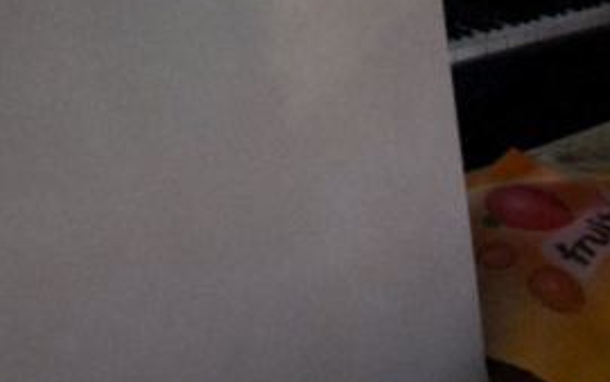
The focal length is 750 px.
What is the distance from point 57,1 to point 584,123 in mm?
1692

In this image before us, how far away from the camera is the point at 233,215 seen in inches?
4.97

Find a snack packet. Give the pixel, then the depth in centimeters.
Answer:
[577, 331], 16.5 centimeters

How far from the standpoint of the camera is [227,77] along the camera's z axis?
121mm

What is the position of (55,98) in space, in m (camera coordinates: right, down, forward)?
(-0.034, -0.012, 0.108)

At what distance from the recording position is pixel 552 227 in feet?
0.620

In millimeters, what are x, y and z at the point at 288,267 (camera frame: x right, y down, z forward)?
(-3, 14, 134)

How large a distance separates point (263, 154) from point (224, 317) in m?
0.028

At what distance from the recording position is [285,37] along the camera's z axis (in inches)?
4.93

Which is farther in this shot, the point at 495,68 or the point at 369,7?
the point at 495,68

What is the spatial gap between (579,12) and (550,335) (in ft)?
4.636

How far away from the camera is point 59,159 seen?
0.109m

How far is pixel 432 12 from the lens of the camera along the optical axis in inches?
5.58

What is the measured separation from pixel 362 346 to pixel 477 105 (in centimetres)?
168.0

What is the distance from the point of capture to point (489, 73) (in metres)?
1.297

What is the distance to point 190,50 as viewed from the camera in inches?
4.61

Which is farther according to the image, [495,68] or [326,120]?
[495,68]
